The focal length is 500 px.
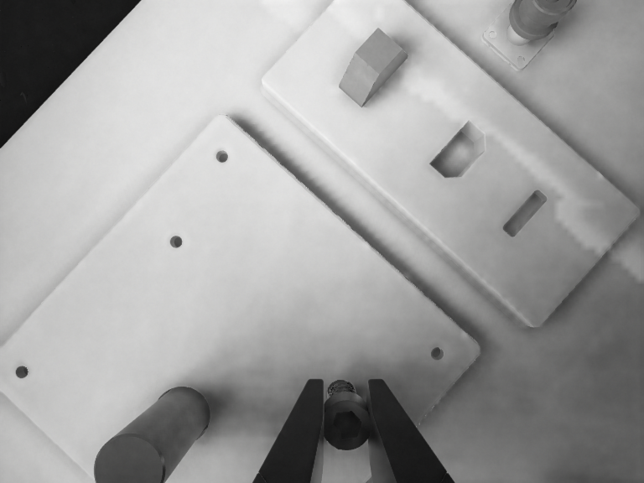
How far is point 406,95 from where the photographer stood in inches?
6.16

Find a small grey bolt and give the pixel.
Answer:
(342, 400)

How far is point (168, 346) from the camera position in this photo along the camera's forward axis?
15.3 centimetres

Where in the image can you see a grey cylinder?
[166,429]

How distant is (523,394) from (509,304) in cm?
3.1

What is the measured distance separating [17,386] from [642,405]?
19.7 cm

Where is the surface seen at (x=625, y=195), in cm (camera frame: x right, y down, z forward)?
(9.9, -1.5, 16.3)

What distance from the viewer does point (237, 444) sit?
152 millimetres

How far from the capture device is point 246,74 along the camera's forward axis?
16.5 centimetres

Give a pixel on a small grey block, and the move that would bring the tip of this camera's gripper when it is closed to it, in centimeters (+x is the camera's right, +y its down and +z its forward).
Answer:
(379, 68), offset (1.1, -8.9, 0.5)

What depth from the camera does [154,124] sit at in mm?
165

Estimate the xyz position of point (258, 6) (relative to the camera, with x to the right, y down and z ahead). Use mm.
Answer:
(-21, -78, 166)

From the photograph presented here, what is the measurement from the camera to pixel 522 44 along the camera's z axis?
0.163 m

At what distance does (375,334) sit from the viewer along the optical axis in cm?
15.3

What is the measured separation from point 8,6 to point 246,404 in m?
0.158

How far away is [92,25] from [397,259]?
13.2cm

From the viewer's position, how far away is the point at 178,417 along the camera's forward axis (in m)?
0.130
